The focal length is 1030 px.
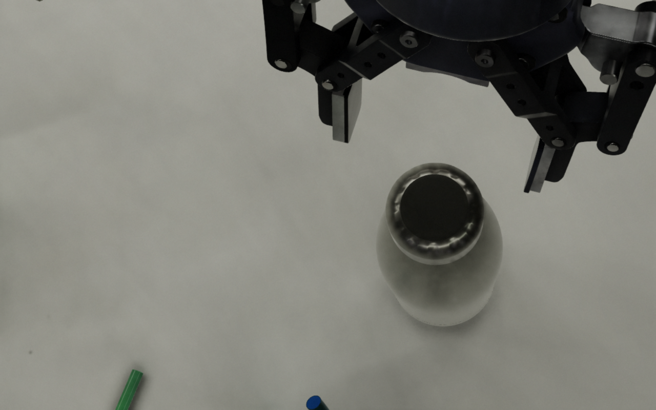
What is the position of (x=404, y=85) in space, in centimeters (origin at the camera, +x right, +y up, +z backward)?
(5.4, 8.5, -73.1)

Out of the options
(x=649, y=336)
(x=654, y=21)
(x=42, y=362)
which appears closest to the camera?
(x=654, y=21)

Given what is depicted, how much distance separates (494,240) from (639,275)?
207mm

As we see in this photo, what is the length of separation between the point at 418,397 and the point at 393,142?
177 mm

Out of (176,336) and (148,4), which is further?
(148,4)

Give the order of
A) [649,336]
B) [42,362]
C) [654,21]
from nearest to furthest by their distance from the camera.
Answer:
1. [654,21]
2. [649,336]
3. [42,362]

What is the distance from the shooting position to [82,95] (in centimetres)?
76.0

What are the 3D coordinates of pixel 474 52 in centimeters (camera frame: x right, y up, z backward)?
(4.9, 5.1, -34.4)

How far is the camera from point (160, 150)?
74.4cm

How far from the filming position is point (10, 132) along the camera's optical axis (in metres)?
0.761

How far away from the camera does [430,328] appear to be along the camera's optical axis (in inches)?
27.43

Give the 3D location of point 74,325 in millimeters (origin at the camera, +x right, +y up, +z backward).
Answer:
(-179, -85, -728)

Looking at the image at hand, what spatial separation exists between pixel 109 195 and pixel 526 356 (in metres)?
0.314

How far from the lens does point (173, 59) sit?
2.481 ft

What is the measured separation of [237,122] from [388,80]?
0.112m

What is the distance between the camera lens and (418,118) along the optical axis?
2.379 ft

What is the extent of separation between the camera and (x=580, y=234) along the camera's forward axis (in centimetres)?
69.6

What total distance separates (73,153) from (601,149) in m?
0.471

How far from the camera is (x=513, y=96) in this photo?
0.360 meters

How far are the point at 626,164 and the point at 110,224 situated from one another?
36.2cm

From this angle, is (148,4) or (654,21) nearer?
(654,21)

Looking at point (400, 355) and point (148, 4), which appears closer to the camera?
point (400, 355)

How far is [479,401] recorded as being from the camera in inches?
26.92
